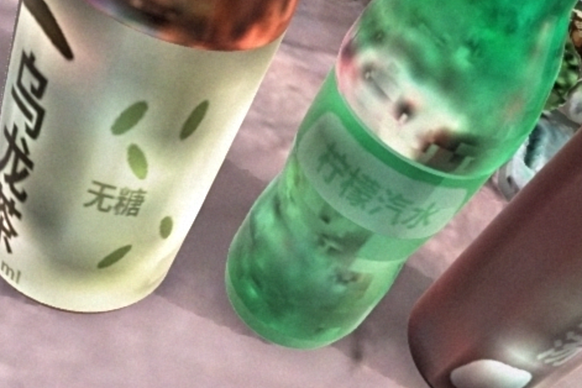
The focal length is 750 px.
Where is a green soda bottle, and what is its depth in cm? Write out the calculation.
Pixel: (418, 94)
Endpoints: (353, 24), (535, 124)
Span in pixels = sqrt((535 - 353)**2 + (124 - 24)**2) = 208 px
True span ~ 6.0 cm
Distance from the camera = focal length * true span / span in pixels = 750 * 6.0 / 208 = 21.6 cm
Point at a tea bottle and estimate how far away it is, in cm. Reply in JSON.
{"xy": [151, 20], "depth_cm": 17.0}
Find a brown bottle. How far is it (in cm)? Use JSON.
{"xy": [528, 293], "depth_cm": 26.6}
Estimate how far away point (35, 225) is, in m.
0.225
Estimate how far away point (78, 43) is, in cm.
17.8
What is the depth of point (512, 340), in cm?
27.7
